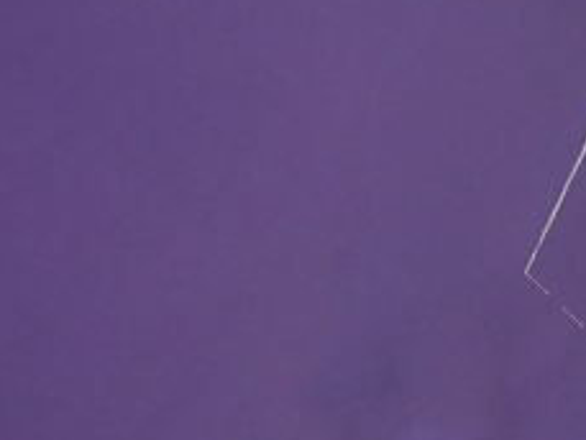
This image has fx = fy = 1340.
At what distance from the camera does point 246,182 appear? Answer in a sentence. Relative to the camera, point 246,182 sits at a depth of 0.347 m.
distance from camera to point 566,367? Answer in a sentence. The distance between the camera and point 566,367 comes out to 0.460 m.
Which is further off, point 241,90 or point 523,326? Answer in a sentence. Of point 241,90 and point 523,326, the one sitting further away is point 523,326.
